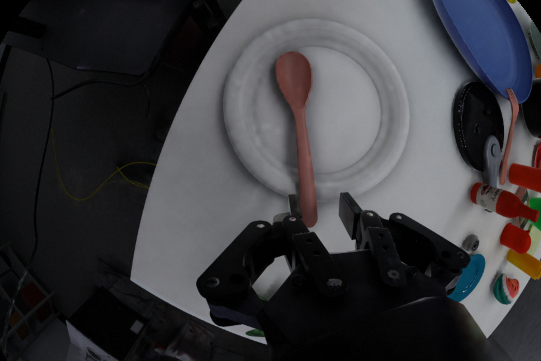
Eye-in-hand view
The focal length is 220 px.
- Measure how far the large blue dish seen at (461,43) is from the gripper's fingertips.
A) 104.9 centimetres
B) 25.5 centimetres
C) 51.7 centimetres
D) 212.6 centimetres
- B
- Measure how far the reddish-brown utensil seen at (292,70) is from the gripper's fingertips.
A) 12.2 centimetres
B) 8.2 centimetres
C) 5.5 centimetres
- A
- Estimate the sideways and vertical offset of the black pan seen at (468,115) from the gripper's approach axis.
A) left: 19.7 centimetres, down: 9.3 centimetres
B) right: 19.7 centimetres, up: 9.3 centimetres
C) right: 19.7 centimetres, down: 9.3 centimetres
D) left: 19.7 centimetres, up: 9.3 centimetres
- B
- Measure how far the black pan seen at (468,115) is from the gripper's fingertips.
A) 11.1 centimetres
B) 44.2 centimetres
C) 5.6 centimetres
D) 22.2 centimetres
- D
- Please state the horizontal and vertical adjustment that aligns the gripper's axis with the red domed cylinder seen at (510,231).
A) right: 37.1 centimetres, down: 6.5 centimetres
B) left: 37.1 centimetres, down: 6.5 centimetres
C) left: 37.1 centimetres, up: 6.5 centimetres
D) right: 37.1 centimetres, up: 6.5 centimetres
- A
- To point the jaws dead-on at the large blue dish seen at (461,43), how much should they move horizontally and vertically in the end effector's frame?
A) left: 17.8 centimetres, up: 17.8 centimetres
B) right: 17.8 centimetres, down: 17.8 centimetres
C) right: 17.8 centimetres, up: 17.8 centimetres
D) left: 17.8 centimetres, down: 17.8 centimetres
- C
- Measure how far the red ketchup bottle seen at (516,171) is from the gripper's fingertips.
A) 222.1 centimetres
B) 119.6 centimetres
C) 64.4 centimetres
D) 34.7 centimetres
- D
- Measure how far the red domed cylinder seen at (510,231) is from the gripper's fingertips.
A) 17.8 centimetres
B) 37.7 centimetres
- B
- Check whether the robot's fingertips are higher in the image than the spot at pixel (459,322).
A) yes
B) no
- A
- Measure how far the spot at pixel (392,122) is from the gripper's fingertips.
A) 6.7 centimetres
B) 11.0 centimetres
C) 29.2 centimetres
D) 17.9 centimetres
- B
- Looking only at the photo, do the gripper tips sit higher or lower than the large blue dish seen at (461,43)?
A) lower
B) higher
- A
